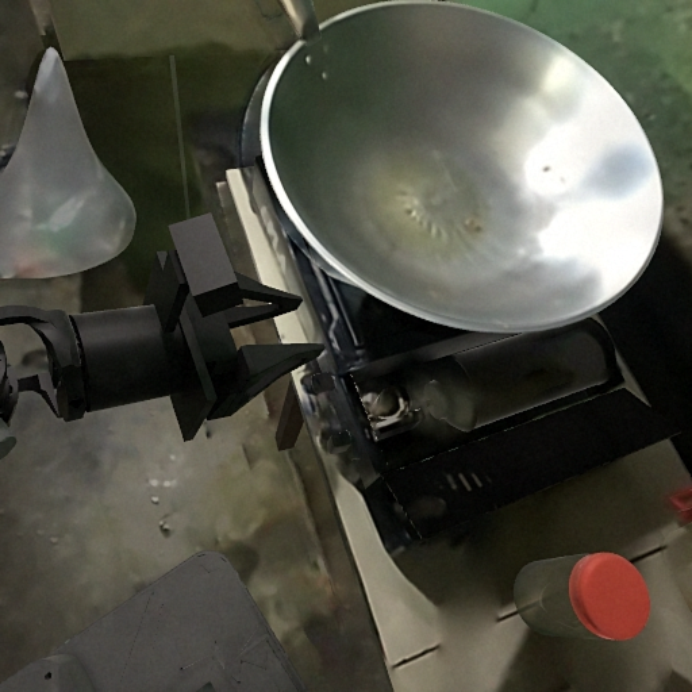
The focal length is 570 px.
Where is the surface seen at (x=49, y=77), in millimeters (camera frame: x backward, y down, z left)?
(-803, -379, 419)

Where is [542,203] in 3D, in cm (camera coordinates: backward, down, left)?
(-52.9, -13.3, -18.3)

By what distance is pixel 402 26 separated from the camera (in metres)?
0.523

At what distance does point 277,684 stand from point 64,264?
0.806 m

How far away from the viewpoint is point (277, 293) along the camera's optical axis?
39.3cm

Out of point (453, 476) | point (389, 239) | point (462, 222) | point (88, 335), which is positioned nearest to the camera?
point (88, 335)

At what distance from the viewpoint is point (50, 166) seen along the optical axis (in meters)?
0.853

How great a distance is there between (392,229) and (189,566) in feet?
2.559

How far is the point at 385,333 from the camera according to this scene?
0.480 meters

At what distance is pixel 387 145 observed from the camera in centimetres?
53.8

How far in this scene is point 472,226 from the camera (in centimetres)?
53.1

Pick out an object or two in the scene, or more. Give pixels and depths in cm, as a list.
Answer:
- silver wok (503, 134): 55.3 cm
- grey gas canister (481, 398): 46.3 cm
- translucent plastic bag (65, 235): 93.6 cm
- clear jar (544, 616): 43.4 cm

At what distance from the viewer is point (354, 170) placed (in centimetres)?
51.4

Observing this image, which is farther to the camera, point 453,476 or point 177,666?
point 177,666

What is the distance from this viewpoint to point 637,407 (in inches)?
19.03

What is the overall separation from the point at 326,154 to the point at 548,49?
23.5 cm

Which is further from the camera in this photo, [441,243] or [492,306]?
[441,243]

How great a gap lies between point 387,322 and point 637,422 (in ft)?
0.728
